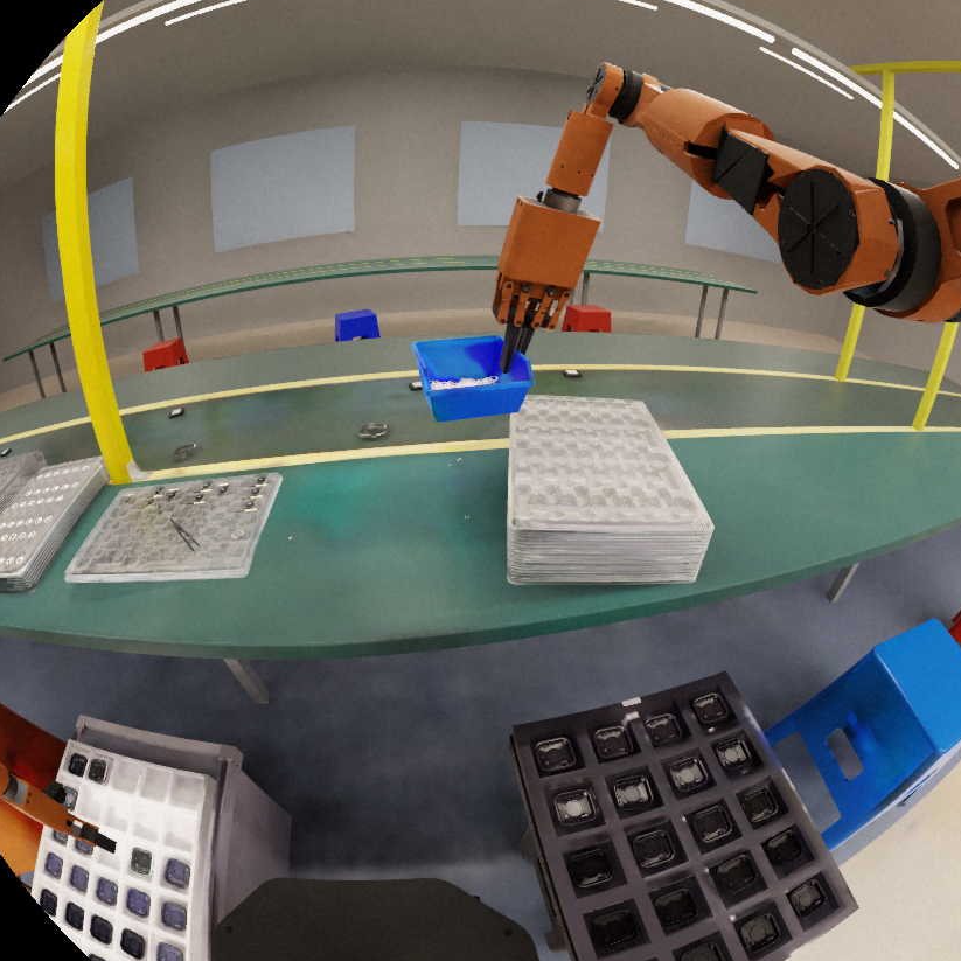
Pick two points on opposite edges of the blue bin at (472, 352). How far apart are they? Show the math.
Real size ≈ 12.7 cm
Opposite edges: (421, 382), (532, 368)
Size in pixels = √((532 - 421)² + (382 - 368)²) = 112 px
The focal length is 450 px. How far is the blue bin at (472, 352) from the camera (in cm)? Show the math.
Depth = focal length × real size / size in pixels = 450 × 12.7 / 112 = 51.0 cm
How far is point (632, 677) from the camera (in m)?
1.210
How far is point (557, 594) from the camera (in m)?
0.486
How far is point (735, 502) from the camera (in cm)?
65.9
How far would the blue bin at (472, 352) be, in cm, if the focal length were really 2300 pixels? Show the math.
Depth = focal length × real size / size in pixels = 2300 × 12.7 / 112 = 260.8 cm
